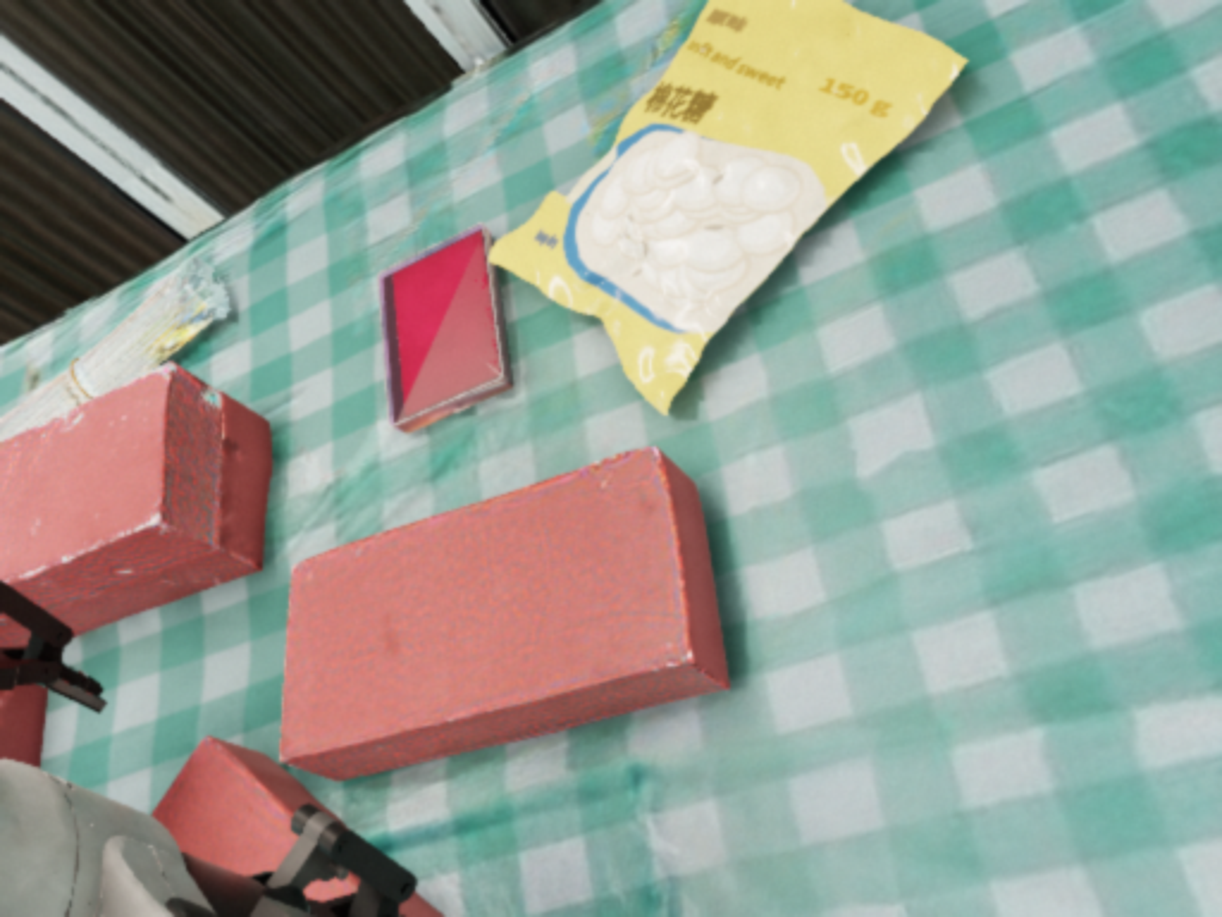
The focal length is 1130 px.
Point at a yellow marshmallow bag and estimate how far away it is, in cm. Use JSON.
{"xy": [784, 142], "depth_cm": 61.9}
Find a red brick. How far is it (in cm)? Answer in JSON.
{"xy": [576, 636], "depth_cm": 53.6}
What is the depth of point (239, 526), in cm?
70.3
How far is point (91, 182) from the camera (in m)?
1.253
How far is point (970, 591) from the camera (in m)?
0.506
